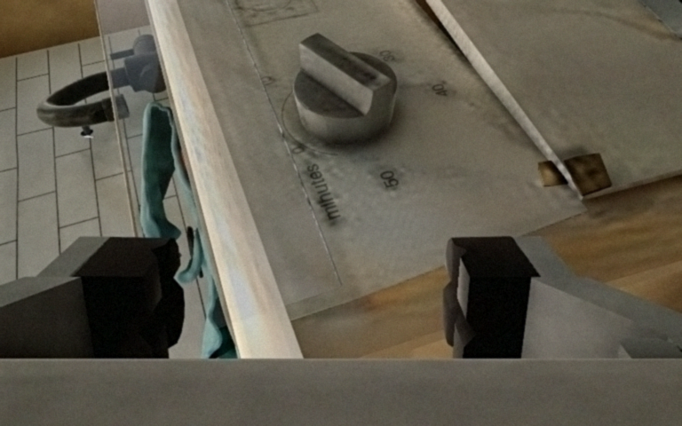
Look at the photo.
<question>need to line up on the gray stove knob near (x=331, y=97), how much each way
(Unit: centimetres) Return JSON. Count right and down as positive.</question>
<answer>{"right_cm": 0.1, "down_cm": -0.9}</answer>
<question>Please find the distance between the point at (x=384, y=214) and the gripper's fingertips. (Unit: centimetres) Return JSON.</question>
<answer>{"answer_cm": 10.2}</answer>
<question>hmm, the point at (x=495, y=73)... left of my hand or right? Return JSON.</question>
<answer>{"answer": "right"}</answer>
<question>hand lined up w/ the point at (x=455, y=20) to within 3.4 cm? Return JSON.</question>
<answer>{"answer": false}</answer>
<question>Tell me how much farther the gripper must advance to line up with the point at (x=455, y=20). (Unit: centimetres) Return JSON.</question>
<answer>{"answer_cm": 17.5}</answer>
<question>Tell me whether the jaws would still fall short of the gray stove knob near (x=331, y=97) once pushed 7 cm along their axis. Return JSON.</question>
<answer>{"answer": true}</answer>
